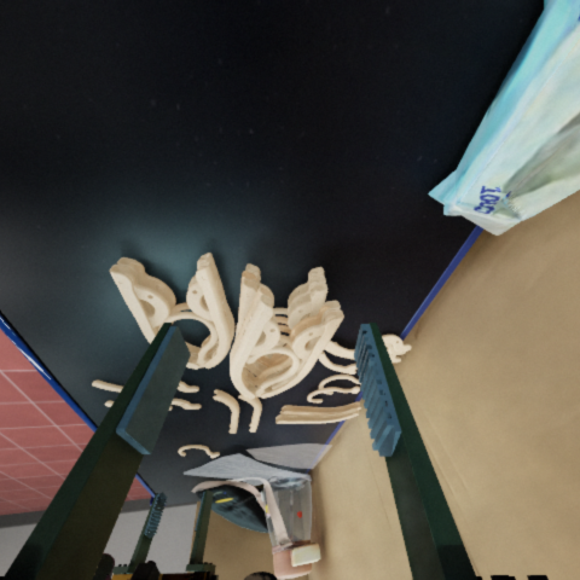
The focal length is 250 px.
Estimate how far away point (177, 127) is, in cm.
13.8
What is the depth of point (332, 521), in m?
0.508
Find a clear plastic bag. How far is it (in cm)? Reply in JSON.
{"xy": [220, 469], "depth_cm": 52.0}
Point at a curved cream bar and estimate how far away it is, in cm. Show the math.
Location: (349, 413)
Endpoints: (275, 421), (358, 414)
Apparent size = √((358 - 275)² + (421 - 414)²) = 83 px
True size ≈ 12.9 cm
Depth = focal length × true size / apparent size = 250 × 12.9 / 83 = 38.9 cm
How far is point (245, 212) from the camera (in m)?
0.174
